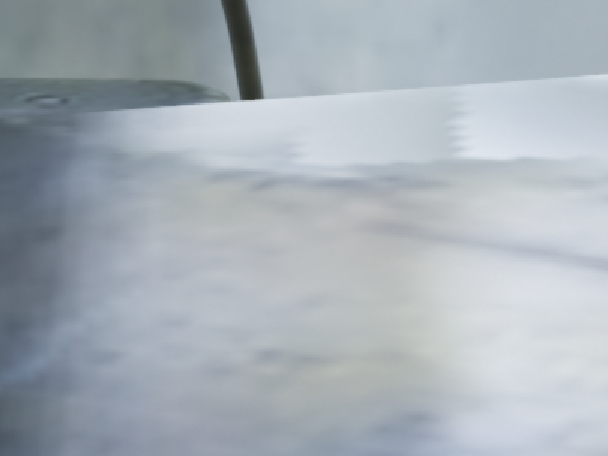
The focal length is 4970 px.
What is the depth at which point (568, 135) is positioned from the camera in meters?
0.976

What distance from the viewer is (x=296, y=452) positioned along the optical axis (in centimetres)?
81.9

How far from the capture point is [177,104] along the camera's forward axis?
193.9 centimetres

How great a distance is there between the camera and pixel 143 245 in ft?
3.005

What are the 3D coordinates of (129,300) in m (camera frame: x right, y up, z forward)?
(-0.031, -0.013, 0.888)

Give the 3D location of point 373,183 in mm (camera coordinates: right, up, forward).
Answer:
(13, 8, 947)

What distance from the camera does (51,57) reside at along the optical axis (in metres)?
1.999

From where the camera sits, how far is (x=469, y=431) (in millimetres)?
826

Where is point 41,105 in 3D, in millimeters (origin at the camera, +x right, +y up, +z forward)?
(-103, 48, 1940)

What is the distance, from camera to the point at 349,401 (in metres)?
0.840

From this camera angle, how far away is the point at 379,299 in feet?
2.908

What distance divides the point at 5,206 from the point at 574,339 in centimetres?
13.1

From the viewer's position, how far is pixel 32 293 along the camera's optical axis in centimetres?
89.3
